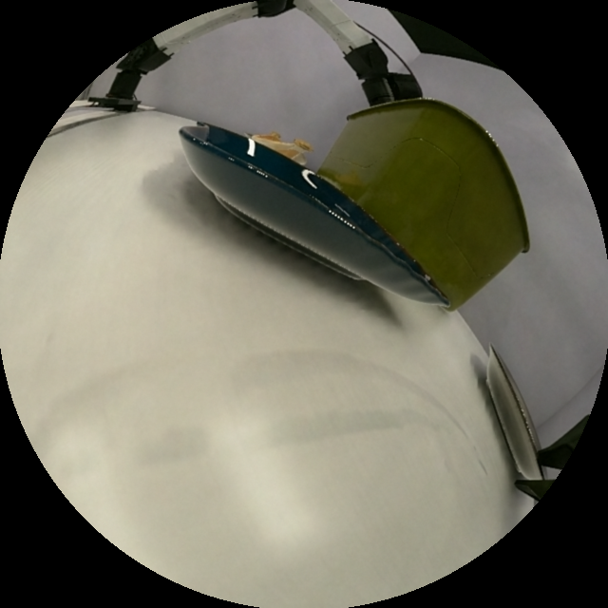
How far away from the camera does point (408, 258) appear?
0.422 feet

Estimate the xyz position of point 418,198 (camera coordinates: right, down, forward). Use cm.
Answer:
(9.9, -9.1, 14.8)

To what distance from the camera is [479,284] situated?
216mm

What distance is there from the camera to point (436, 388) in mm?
92

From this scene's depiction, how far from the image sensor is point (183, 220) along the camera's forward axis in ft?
0.23

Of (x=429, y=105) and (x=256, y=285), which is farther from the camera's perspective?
(x=429, y=105)

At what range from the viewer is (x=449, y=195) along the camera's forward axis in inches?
5.39

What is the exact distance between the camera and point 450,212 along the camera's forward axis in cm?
14.8

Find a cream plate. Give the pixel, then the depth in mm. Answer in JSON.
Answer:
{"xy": [503, 392], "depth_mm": 126}

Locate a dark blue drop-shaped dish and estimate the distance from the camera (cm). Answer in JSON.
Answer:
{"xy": [329, 228], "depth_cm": 6.9}

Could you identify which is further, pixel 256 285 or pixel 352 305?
pixel 352 305

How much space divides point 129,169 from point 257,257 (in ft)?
0.31

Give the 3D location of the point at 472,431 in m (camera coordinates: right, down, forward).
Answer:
(0.105, 0.080, 0.085)

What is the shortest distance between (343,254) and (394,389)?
57 mm

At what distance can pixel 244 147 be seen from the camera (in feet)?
0.50

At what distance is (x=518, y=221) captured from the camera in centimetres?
14.1

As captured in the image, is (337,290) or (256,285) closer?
(256,285)

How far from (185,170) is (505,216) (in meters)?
0.30

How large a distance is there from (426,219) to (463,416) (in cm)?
15.9
